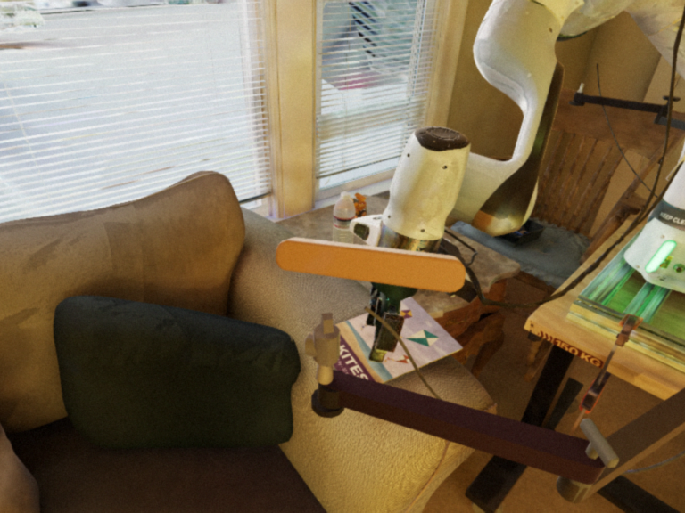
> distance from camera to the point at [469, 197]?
23.2 in.
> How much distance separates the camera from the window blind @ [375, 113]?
64.6 in.
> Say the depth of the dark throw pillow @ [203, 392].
28.6 in.
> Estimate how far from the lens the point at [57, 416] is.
32.6 in.
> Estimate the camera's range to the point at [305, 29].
50.5 in.
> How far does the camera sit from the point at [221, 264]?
38.2 in.
